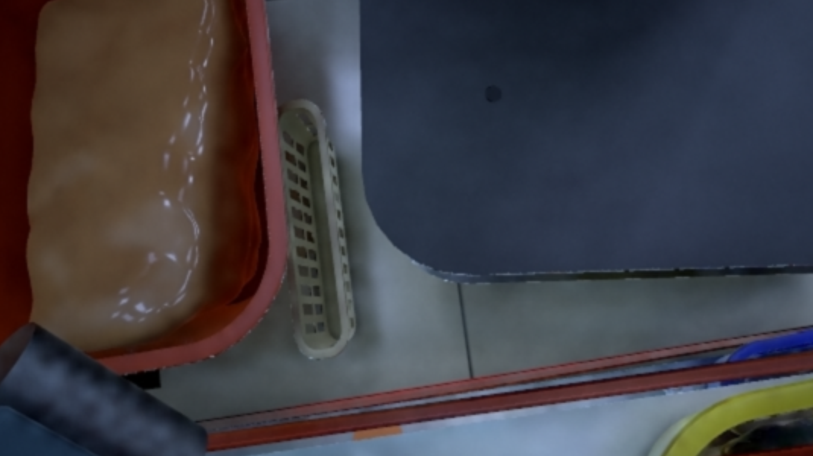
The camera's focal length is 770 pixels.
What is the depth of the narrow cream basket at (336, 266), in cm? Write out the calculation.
Actual span: about 28.7 cm
Opposite edges: (296, 100), (328, 358)
Span in the image = sqrt((328 - 296)^2 + (358 - 100)^2) = 260 px
Depth = focal length * actual span / span in the image = 770 * 28.7 / 260 = 85.0 cm
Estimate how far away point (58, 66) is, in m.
0.854
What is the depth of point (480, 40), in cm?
59.0
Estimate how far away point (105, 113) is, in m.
0.810
